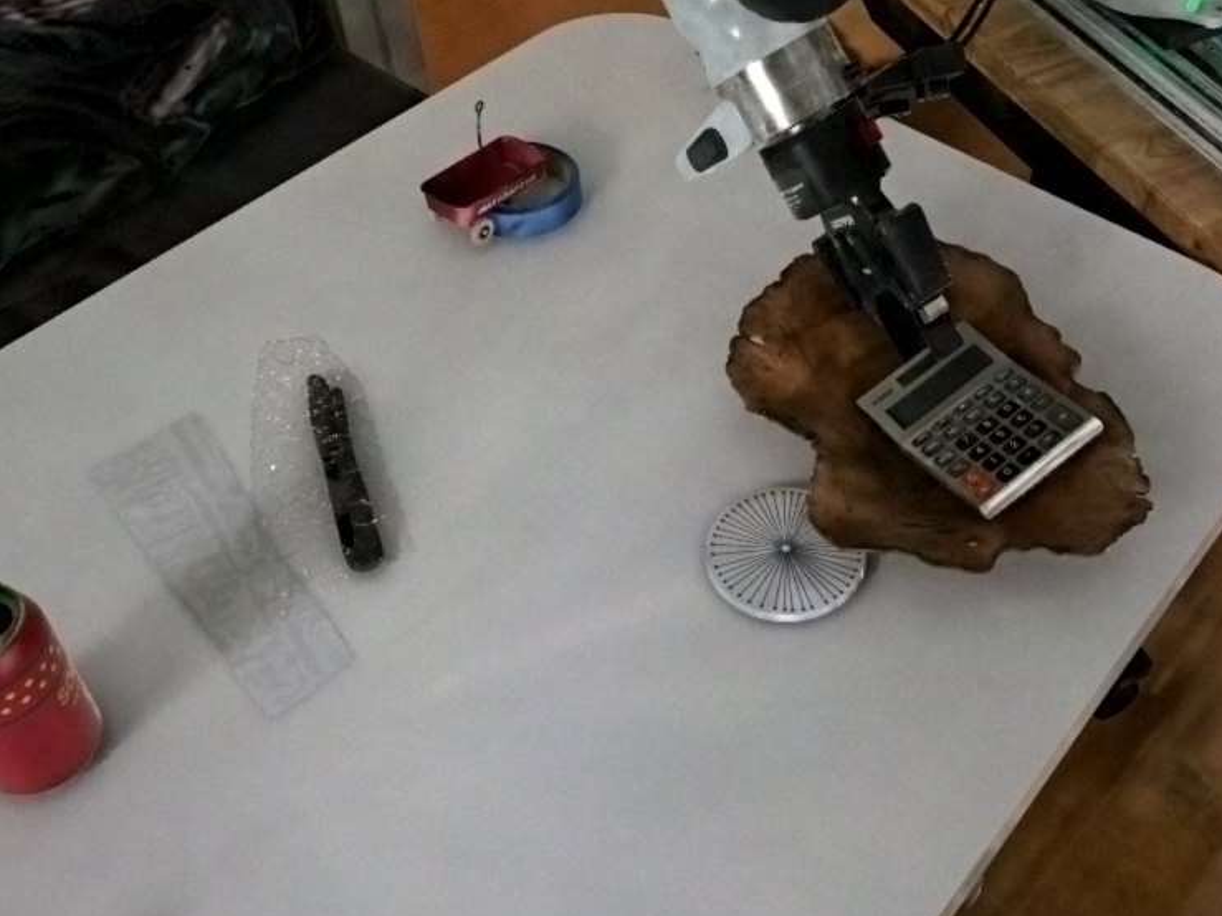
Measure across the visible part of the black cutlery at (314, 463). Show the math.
Real span ≈ 8.3 cm
Endpoints: (251, 485), (378, 443)
Span in pixels = √((378 - 251)² + (485 - 443)²) = 134 px
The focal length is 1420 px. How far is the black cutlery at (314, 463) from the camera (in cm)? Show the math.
Distance = focal length · real span / span in pixels = 1420 · 8.3 / 134 = 88.0 cm
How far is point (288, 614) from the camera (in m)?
0.862
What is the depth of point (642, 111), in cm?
123.8
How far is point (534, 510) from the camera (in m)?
0.926
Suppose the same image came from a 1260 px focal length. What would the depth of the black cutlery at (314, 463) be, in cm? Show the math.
Distance = focal length · real span / span in pixels = 1260 · 8.3 / 134 = 78.0 cm
